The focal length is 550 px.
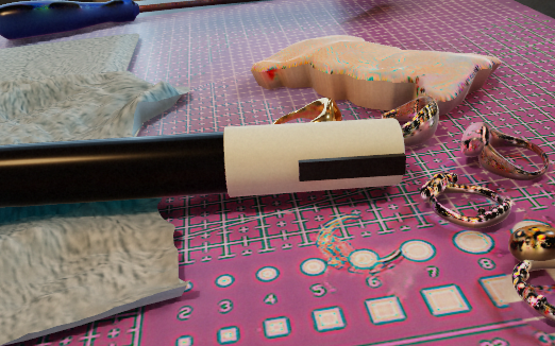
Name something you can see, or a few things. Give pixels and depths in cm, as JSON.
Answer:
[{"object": "blue screwdriver", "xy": [12, 21], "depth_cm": 31.5}, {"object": "gold jewelry", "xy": [527, 242], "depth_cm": 11.6}, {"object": "chunky ring", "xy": [416, 108], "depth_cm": 18.3}]

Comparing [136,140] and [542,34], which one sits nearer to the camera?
[136,140]

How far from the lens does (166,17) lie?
0.35 metres

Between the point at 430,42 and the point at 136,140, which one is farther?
the point at 430,42

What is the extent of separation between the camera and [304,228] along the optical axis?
0.14 m

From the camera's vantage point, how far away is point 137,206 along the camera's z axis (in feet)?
0.51

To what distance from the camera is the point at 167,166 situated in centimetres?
14.2

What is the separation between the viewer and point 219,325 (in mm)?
116

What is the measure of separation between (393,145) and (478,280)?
4.1 centimetres

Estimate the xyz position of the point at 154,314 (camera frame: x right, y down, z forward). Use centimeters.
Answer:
(-2.7, 3.1, 12.0)

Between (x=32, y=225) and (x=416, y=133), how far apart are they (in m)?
0.11

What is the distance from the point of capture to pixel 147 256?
135mm

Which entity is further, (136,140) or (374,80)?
(374,80)

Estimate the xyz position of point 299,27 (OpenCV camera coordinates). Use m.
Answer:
(0.012, -0.080, 0.303)

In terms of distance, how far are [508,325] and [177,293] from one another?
0.07m

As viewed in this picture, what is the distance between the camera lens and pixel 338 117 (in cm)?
18.0

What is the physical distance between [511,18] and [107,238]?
0.23 meters

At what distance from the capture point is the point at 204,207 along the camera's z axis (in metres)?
0.16
